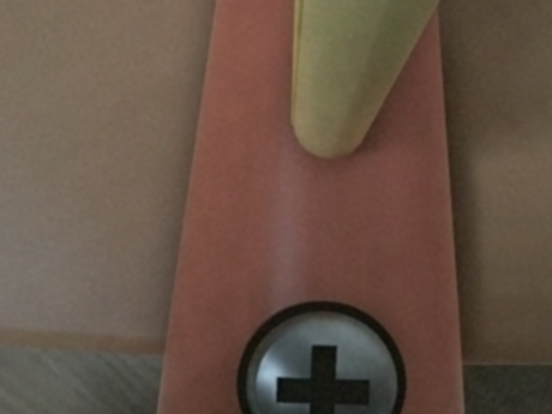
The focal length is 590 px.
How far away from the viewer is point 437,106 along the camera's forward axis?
0.208 ft

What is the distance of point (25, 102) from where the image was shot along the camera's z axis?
0.074 meters

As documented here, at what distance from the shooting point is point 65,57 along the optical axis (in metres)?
0.074

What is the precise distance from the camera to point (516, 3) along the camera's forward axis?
74mm

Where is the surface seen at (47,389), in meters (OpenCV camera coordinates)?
(-0.090, 0.072, 0.228)

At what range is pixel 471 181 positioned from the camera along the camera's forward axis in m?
0.074

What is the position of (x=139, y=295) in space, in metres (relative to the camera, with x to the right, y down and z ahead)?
(-0.017, 0.011, 0.074)

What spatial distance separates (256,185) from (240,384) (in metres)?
0.020

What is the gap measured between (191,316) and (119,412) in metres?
0.187

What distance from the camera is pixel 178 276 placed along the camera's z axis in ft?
0.226

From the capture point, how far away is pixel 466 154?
0.074 metres

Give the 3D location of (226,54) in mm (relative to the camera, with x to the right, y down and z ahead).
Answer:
(-5, -15, 62)

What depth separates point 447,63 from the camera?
0.242ft

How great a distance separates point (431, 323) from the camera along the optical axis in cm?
6.1

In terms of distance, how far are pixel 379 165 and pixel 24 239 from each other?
0.151 feet
